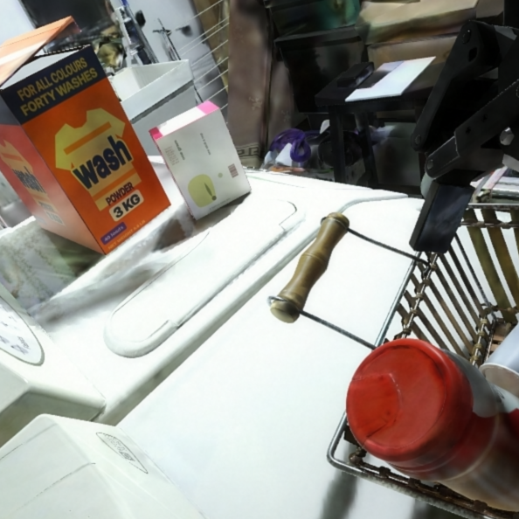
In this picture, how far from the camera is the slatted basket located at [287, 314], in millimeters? Roughly 288 mm from the viewpoint.
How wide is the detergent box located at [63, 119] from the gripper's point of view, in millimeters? About 374 mm, judging by the image.
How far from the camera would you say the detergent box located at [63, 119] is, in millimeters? Depth: 627 mm.
